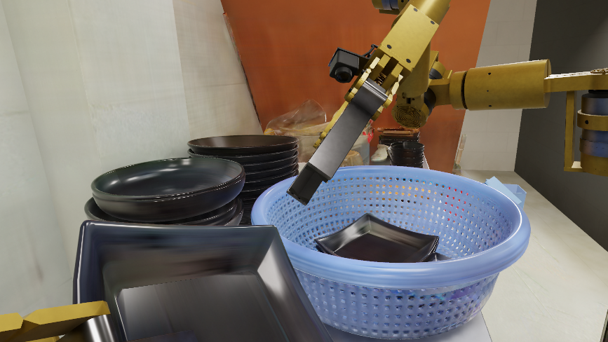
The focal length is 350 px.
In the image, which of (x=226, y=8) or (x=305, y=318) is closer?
(x=305, y=318)

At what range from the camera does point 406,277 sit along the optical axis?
1.125 feet

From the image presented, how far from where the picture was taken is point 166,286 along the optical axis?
0.640 feet

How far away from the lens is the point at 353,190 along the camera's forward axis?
2.323 feet

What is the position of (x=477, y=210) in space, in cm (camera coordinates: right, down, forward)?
(29.3, 6.7, 57.0)

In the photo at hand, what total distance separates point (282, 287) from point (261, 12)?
112.7 cm

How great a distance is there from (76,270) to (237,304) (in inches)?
3.93

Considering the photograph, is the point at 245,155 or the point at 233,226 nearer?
the point at 233,226

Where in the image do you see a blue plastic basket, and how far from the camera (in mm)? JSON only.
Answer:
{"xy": [336, 277], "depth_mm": 365}

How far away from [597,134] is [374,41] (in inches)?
31.44

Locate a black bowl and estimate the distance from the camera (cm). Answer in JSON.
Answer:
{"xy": [196, 169], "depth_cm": 63.6}

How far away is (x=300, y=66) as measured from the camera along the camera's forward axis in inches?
51.48

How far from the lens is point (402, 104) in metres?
0.684

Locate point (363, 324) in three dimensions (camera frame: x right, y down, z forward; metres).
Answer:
(0.071, 0.181, 0.408)

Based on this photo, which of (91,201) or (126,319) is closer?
(126,319)

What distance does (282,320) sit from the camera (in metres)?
0.239

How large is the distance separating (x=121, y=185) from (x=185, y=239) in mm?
410

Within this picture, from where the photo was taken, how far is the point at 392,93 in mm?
285

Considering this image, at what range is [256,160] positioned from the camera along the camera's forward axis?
2.199ft
